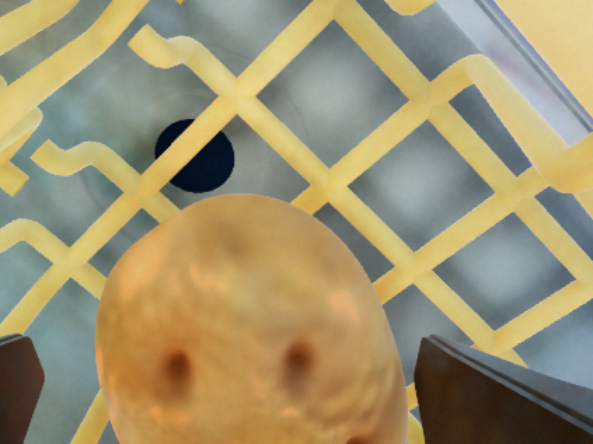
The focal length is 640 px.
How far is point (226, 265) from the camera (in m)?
0.102
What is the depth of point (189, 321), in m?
0.102
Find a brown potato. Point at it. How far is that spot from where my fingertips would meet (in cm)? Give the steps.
Where the fingertips would meet: at (227, 354), depth ~ 10.9 cm
Brown potato: at (299, 404), depth ~ 10.4 cm
Ahead = object depth - fingertip depth = 10.4 - 10.9 = -0.5 cm
Right of the fingertips ~ 1.2 cm
Down from the fingertips ~ 0.7 cm
Straight-line distance = sqrt(ahead**2 + right**2 + down**2) = sqrt((-0.5)**2 + 1.2**2 + 0.7**2) = 1.5 cm
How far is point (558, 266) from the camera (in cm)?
13.4
